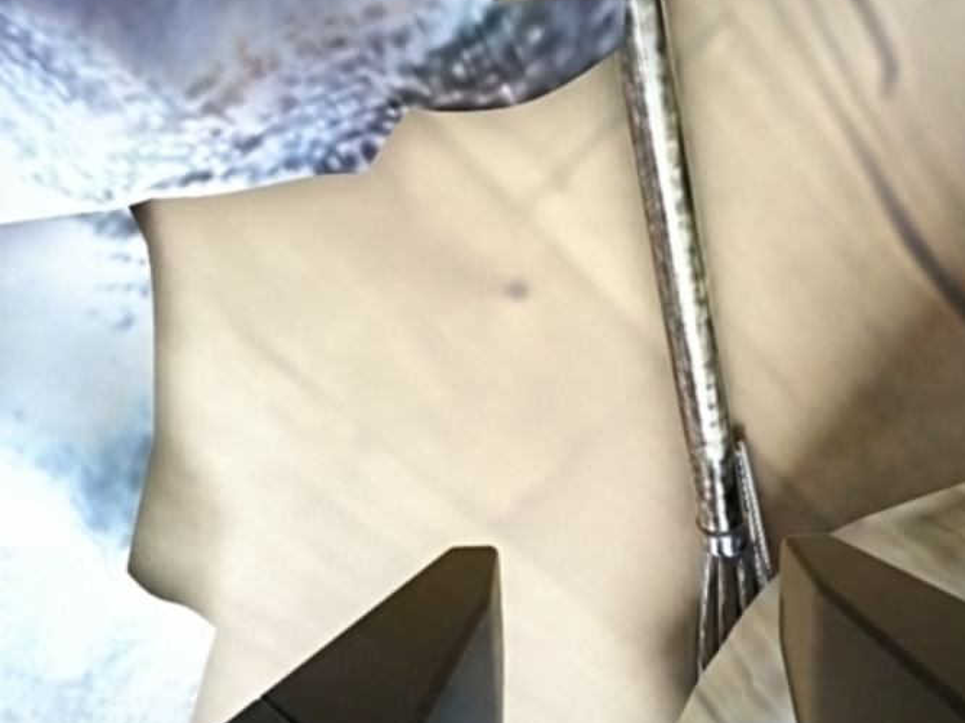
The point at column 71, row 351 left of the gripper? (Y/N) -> Y
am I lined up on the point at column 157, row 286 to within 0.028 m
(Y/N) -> N
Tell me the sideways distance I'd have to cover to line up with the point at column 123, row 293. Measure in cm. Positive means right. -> -5.3
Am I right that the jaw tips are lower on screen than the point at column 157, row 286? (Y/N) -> Y
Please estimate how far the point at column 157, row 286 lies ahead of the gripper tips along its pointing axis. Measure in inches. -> 1.6
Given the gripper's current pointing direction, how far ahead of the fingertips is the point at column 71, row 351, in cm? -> 3.1
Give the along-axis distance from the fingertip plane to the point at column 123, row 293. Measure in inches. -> 1.4
